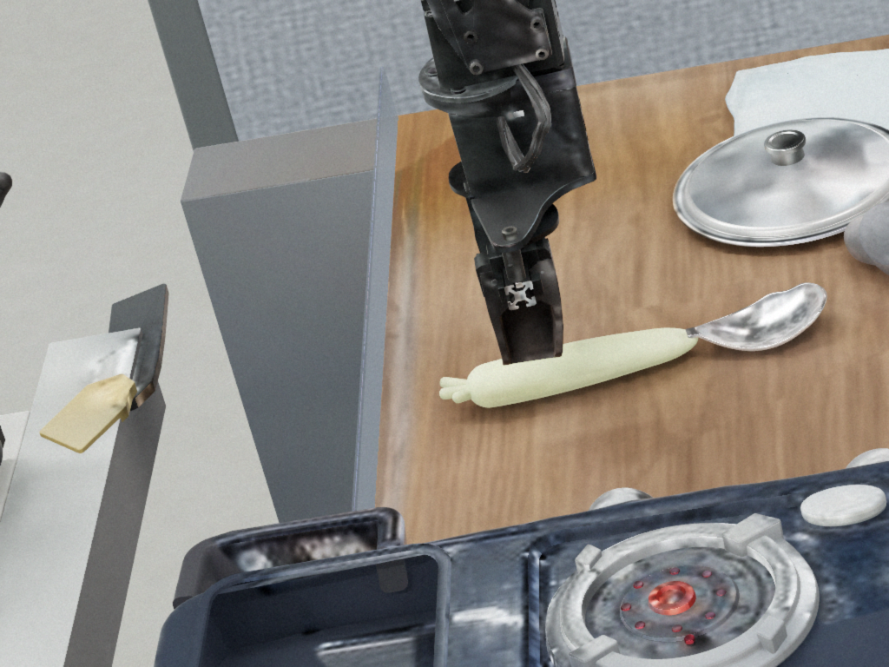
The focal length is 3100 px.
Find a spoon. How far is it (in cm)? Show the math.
Pixel: (515, 386)
Endpoints: (453, 399), (824, 306)
Size in the image = √((824 − 453)² + (399 − 306)²) = 382 px
Actual size ≈ 14.5 cm
Distance from the camera = focal length × actual size ÷ size in the image = 3100 × 14.5 ÷ 382 = 117.7 cm
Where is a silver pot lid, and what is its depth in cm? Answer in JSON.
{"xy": [793, 193], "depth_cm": 124.1}
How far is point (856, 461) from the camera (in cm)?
103.6
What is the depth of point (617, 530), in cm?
102.0
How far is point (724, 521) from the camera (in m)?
1.013
